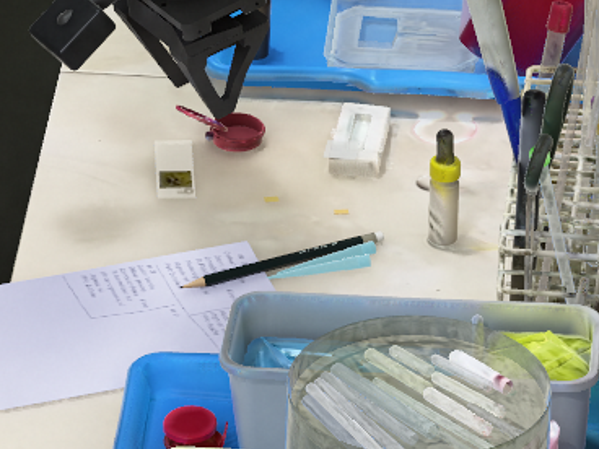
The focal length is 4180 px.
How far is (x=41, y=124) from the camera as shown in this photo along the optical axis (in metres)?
3.988

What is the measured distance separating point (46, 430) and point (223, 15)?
32.0 centimetres

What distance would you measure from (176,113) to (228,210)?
0.446ft

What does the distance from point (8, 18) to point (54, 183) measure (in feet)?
3.707

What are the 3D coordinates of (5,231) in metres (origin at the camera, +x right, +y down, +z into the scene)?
(-0.285, 0.007, 4.054)

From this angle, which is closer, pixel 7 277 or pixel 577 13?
pixel 577 13

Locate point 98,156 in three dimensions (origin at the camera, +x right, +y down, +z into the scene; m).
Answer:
(-0.137, -0.046, 2.850)

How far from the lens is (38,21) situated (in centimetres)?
271.5

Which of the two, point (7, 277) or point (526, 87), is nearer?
point (526, 87)

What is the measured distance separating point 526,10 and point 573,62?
0.088 m

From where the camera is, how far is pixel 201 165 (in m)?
2.843

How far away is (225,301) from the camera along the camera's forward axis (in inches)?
105.99

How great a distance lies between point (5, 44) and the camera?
3946 mm

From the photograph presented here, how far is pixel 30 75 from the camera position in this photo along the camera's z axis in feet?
12.997

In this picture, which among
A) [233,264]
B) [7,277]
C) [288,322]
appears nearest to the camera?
[288,322]

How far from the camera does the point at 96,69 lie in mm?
2955

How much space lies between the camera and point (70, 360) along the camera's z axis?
262.9cm
